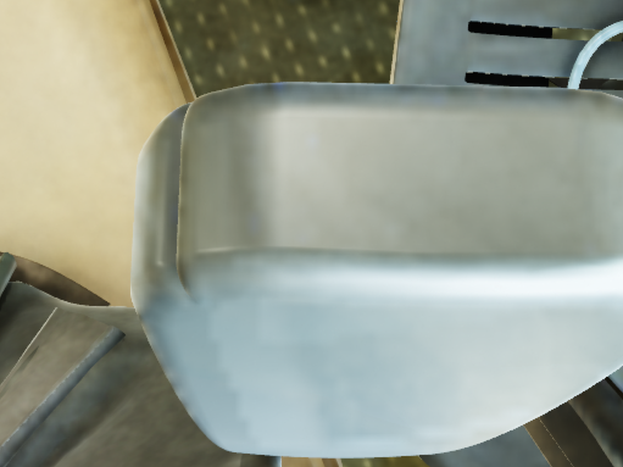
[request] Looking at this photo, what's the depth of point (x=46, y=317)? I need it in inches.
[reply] 16.8 in.
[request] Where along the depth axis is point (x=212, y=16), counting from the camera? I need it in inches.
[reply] 38.9 in.
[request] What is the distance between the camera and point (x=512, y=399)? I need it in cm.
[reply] 11.7 cm.
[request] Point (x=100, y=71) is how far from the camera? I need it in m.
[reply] 0.531 m.
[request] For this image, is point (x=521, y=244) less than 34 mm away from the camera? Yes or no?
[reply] No.
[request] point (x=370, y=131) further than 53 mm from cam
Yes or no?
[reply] Yes.
